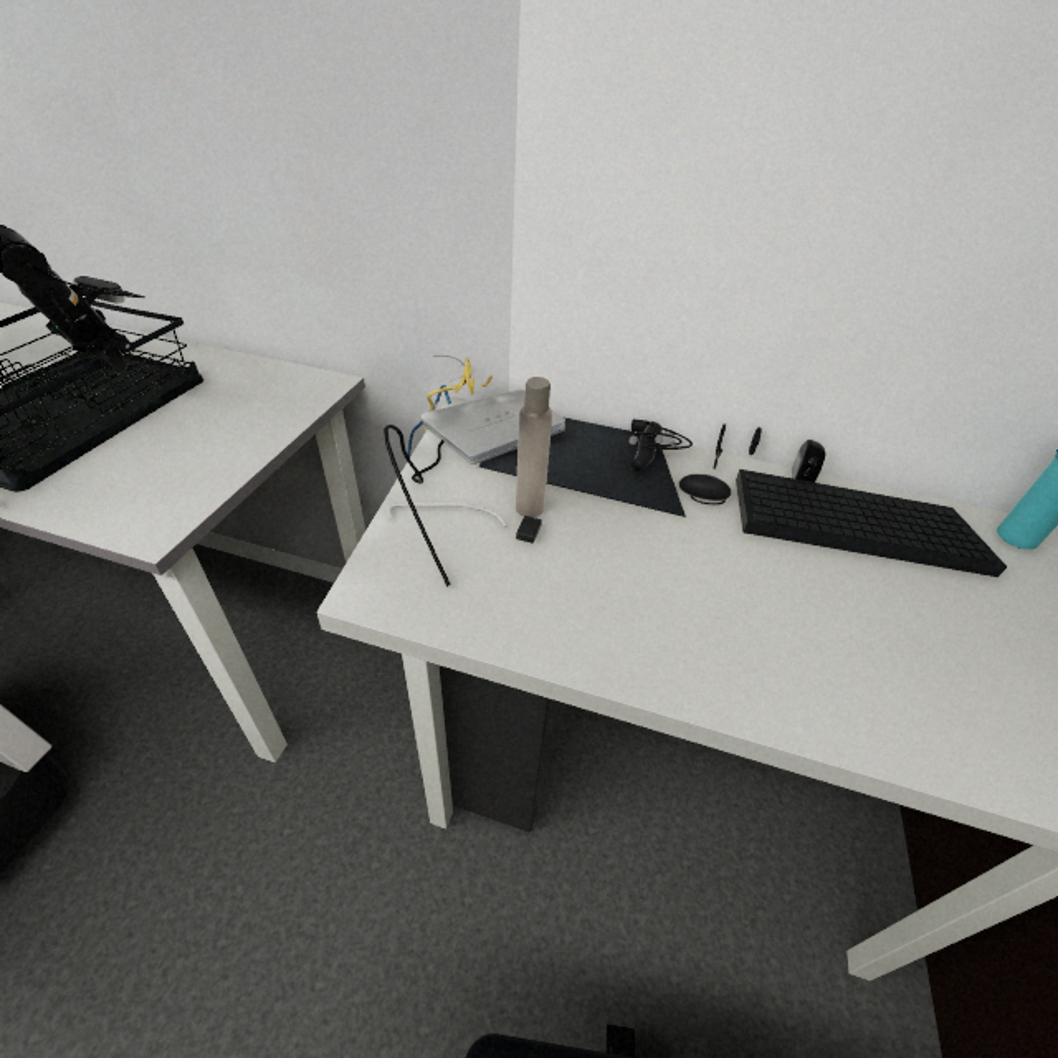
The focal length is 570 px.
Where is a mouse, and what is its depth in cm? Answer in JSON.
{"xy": [706, 485], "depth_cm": 98.0}
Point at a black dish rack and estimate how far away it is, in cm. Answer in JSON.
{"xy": [57, 386], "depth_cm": 93.4}
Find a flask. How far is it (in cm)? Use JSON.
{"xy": [541, 415], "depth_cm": 80.9}
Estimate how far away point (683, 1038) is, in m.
1.04
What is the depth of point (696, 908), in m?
1.20
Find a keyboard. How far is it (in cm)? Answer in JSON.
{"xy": [815, 521], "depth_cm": 92.3}
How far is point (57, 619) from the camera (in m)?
1.65
